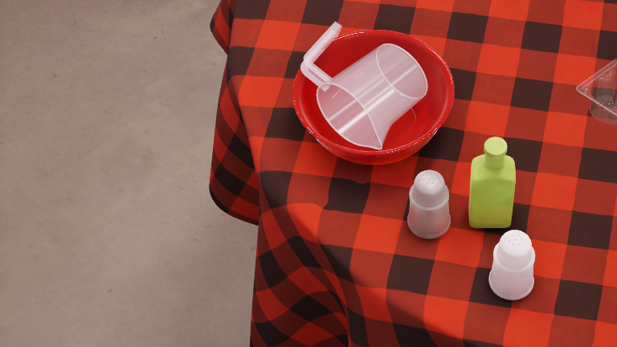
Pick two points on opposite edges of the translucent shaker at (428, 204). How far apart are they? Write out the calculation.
Physical size ≈ 3.7 cm
Endpoints: (409, 204), (448, 204)
Apparent size = 448 - 409 = 39 px
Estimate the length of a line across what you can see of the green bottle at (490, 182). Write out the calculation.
Physical size ≈ 4.2 cm
Endpoints: (470, 181), (514, 184)
Apparent size = sqrt((514 - 470)^2 + (184 - 181)^2) = 44 px
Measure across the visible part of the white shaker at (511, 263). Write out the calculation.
Physical size ≈ 3.9 cm
Endpoints: (492, 263), (533, 265)
Apparent size = sqrt((533 - 492)^2 + (265 - 263)^2) = 41 px
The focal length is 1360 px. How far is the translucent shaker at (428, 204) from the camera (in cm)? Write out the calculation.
Distance = focal length * physical size / apparent size = 1360 * 3.7 / 39 = 129.0 cm
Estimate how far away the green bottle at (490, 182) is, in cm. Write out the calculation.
Distance = focal length * physical size / apparent size = 1360 * 4.2 / 44 = 129.8 cm
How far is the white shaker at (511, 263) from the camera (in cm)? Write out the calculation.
Distance = focal length * physical size / apparent size = 1360 * 3.9 / 41 = 129.4 cm
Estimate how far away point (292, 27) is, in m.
1.52
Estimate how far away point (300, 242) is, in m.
1.41
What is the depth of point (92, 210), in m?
2.29
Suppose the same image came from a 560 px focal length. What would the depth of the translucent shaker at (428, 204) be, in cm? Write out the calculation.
Distance = focal length * physical size / apparent size = 560 * 3.7 / 39 = 53.1 cm
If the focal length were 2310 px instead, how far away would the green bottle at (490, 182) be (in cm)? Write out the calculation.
Distance = focal length * physical size / apparent size = 2310 * 4.2 / 44 = 220.5 cm
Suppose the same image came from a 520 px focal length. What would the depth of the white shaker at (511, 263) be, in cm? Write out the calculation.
Distance = focal length * physical size / apparent size = 520 * 3.9 / 41 = 49.5 cm
